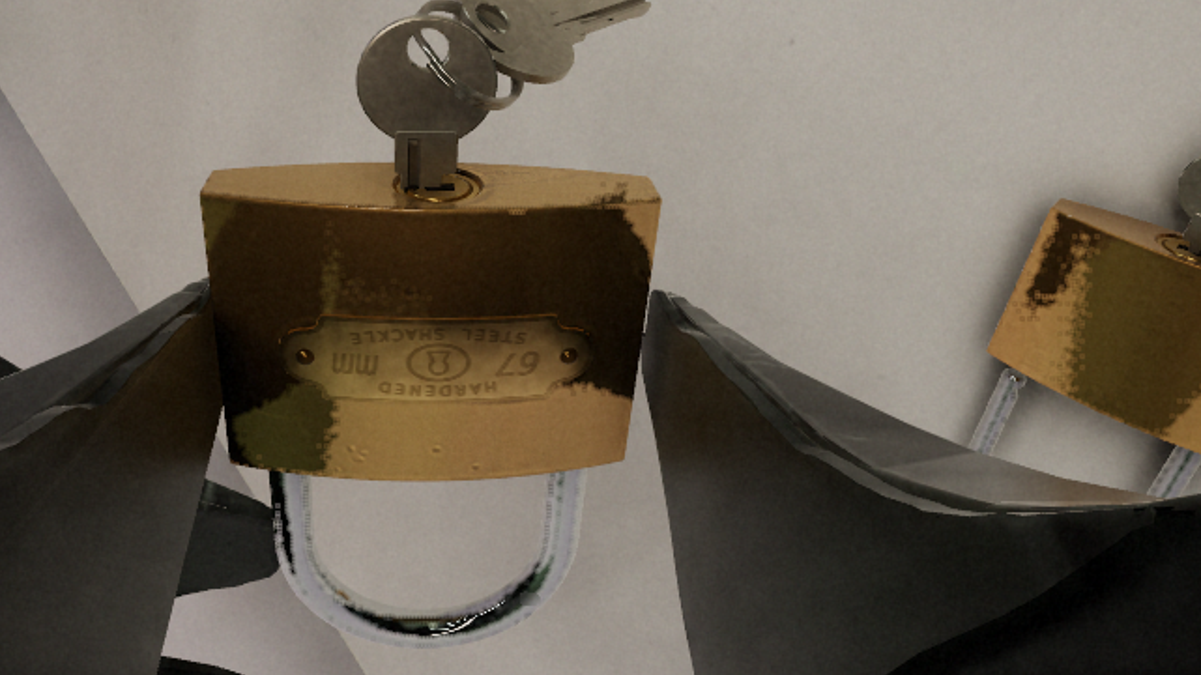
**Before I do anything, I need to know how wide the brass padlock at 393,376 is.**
Somewhere near 2.6 inches.

